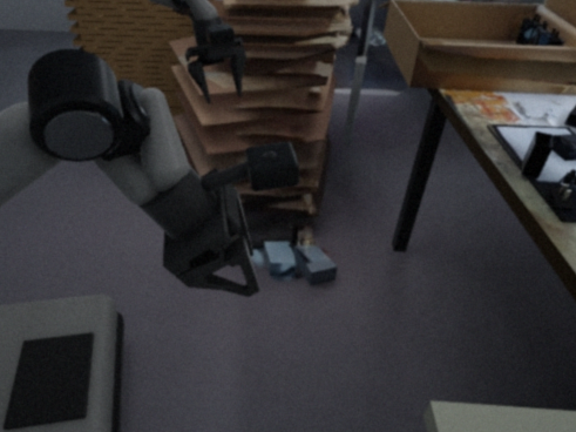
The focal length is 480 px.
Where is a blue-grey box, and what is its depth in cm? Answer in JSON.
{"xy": [282, 264], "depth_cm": 145.9}
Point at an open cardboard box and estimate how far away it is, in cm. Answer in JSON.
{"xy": [420, 53], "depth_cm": 88.8}
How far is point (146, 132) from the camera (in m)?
0.384
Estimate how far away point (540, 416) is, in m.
0.404
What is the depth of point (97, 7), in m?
1.605
